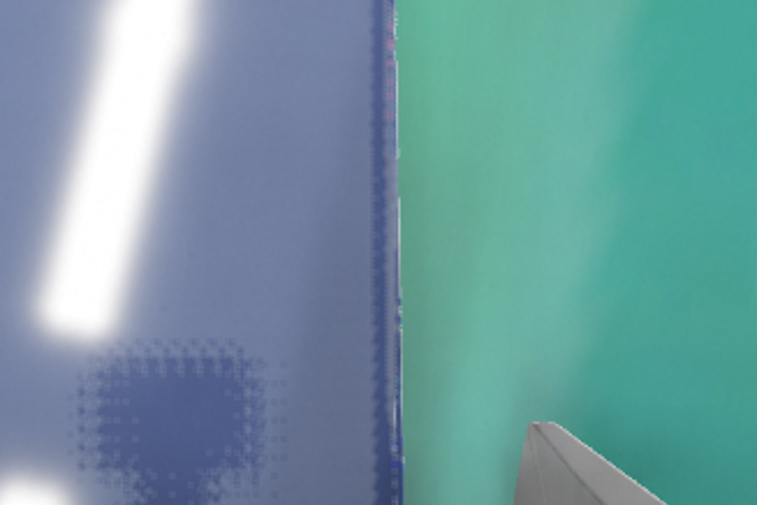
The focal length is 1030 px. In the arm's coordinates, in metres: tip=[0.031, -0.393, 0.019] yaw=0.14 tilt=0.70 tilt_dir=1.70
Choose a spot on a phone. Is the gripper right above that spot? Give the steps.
Phone: pixel (89, 147)
Spot straight below the gripper: (157, 463)
Gap right in the picture: about -0.010 m
Gap up in the picture: about 0.043 m
Picture right, in the arm's axes = (cos(yaw), sin(yaw)) = (cos(0.14), sin(0.14)) = (0.990, 0.140)
Picture up, in the arm's axes = (-sin(yaw), cos(yaw)) = (-0.140, 0.990)
Move = gap right * picture right + gap up * picture up = -0.010 * (0.990, 0.140) + 0.043 * (-0.140, 0.990) = (-0.016, 0.041) m
Goal = tip + move = (0.031, -0.393) + (-0.016, 0.041) = (0.015, -0.352) m
Length of the move = sqrt((-0.016)^2 + 0.041^2) = 0.044 m
Lined up (within 0.02 m)? 0.044 >= 0.02, so no
